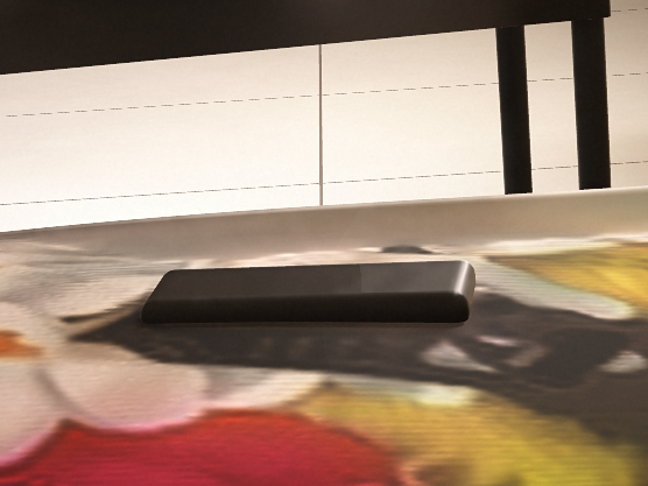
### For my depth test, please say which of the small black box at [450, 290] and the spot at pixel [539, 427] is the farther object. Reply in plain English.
My answer is the small black box at [450, 290].

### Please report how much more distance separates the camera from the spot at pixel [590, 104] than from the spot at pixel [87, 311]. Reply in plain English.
Close to 0.239 m.

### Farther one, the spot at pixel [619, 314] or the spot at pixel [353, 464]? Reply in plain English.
The more distant is the spot at pixel [619, 314].

